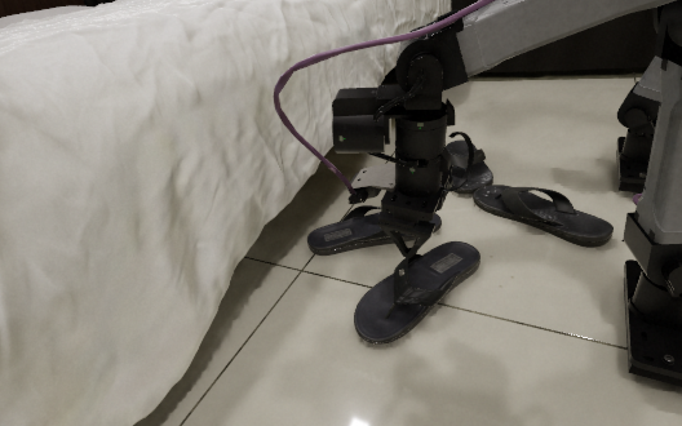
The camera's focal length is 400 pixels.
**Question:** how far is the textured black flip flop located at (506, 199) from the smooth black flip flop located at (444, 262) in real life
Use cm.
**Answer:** 21.0 centimeters

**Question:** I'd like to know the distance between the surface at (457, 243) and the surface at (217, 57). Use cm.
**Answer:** 53.5 centimeters

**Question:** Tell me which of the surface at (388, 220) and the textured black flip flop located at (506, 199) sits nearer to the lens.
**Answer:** the surface at (388, 220)

